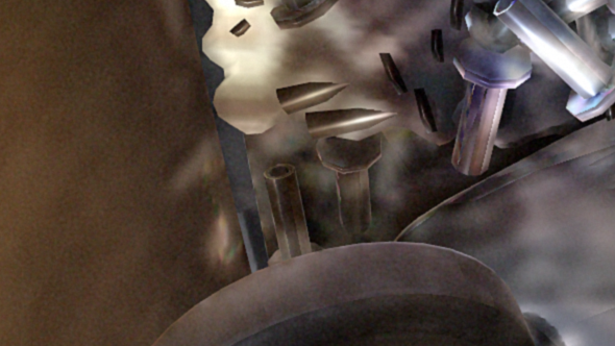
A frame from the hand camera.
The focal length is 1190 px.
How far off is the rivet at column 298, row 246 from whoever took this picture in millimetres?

Its depth is about 232mm.

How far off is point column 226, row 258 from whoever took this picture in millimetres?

Its depth is about 242mm.

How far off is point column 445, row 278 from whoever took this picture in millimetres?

Its depth is about 115mm.

